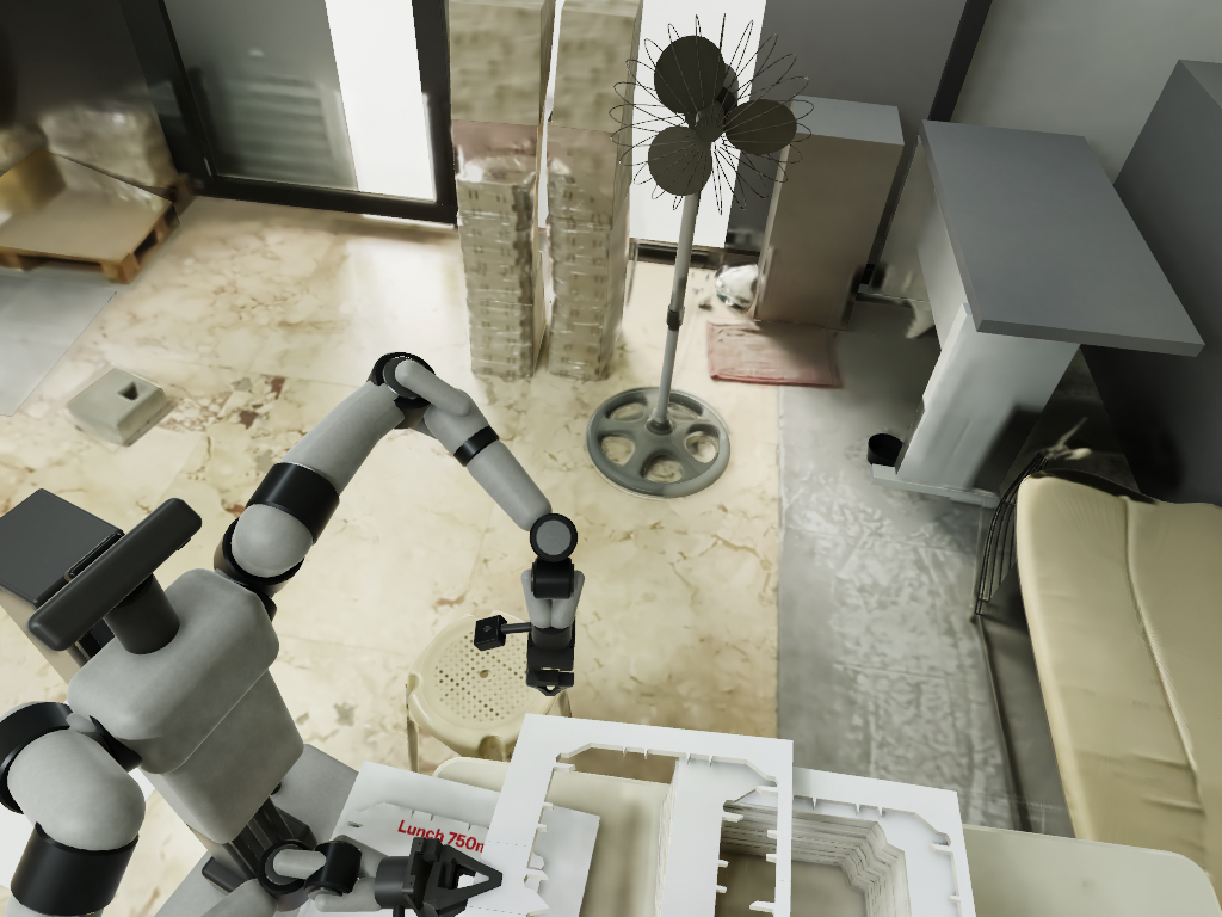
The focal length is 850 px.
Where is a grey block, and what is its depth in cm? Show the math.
Position in the image: (107, 431)
Opposite edges: (84, 431), (141, 379)
Size in pixels = sqrt((141 - 84)^2 + (431 - 379)^2) = 77 px
True size: about 23.6 cm
Distance from the camera = focal length * true size / size in pixels = 850 * 23.6 / 77 = 260.5 cm
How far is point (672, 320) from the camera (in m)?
2.376
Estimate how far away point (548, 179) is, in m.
2.441
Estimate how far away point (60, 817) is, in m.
0.756
